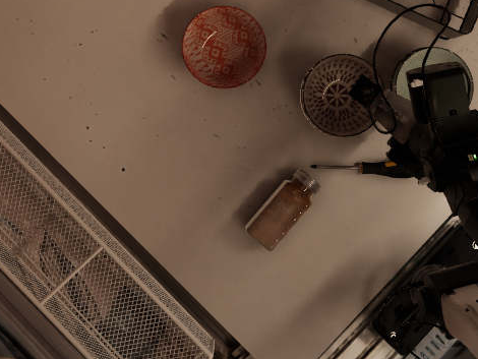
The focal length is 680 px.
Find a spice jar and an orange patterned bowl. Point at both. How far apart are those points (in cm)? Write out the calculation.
Spice jar: at (292, 191), depth ≈ 94.6 cm
Orange patterned bowl: at (227, 56), depth ≈ 98.9 cm
Offset across the image ≈ 21.2 cm
Depth offset = 98.9 - 94.6 = 4.3 cm
Total distance = sqrt(offset across the image^2 + depth offset^2) = sqrt(21.2^2 + 4.3^2) = 21.6 cm
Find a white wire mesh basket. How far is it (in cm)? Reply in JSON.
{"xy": [108, 249], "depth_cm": 61.5}
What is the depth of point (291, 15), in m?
1.011
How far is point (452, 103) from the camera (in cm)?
71.6
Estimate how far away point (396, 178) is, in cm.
100.8
